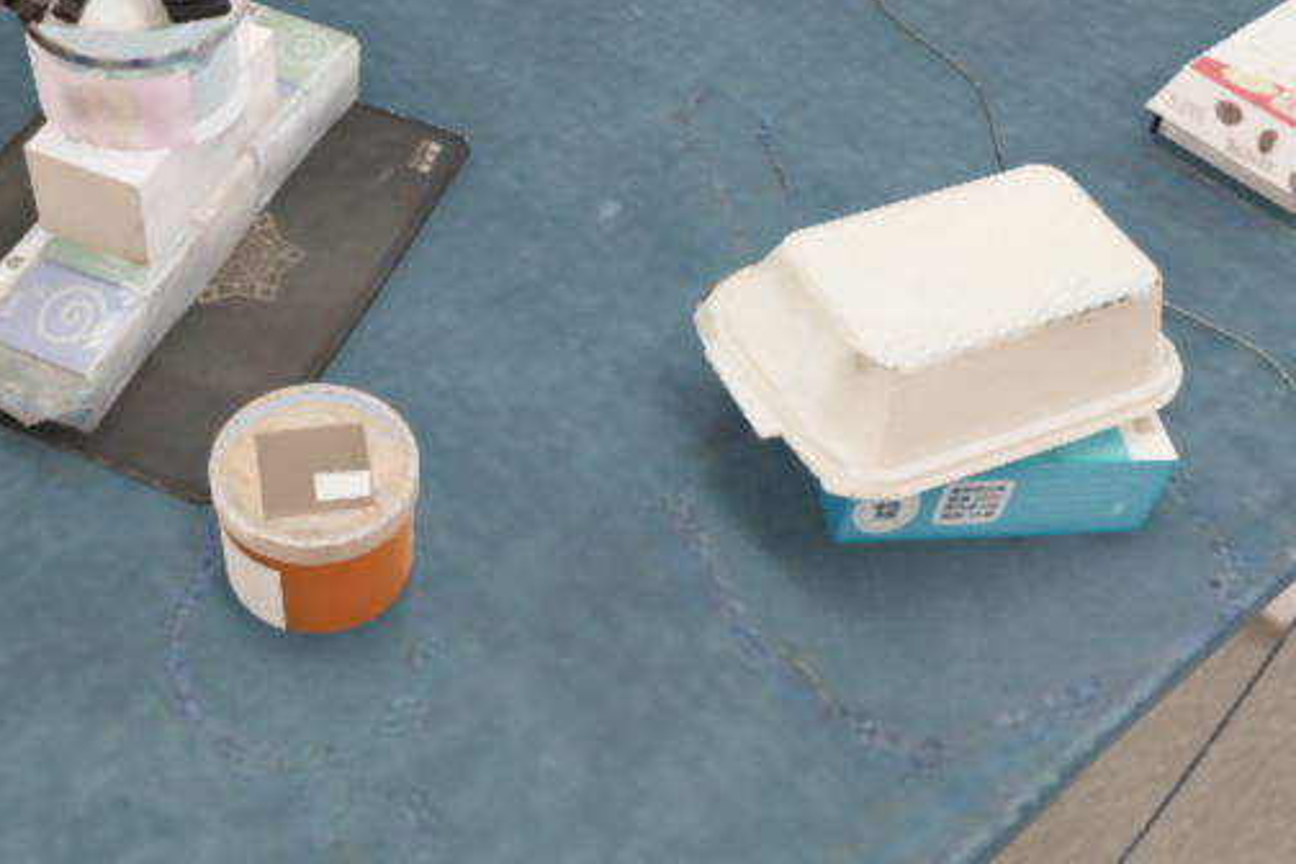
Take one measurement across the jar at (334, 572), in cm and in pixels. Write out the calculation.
Real span ≈ 7.5 cm
Opposite edges: (229, 578), (408, 568)
Span in pixels = √((408 − 229)² + (578 − 568)²) = 179 px
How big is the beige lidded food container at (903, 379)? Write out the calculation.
Real span ≈ 18.0 cm
Opposite edges: (735, 402), (1151, 263)
Span in pixels = √((1151 − 735)² + (402 − 263)²) = 439 px
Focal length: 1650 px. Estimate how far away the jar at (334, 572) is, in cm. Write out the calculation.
Depth = focal length × real span ÷ span in pixels = 1650 × 7.5 ÷ 179 = 69.1 cm
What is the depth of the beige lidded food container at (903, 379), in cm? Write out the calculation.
Depth = focal length × real span ÷ span in pixels = 1650 × 18.0 ÷ 439 = 67.7 cm
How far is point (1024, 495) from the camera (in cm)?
71.8
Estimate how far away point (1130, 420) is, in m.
0.69
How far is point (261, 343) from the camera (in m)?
0.80
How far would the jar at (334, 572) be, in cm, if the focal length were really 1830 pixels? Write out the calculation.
Depth = focal length × real span ÷ span in pixels = 1830 × 7.5 ÷ 179 = 76.7 cm
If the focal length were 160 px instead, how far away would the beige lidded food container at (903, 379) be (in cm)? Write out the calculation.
Depth = focal length × real span ÷ span in pixels = 160 × 18.0 ÷ 439 = 6.6 cm
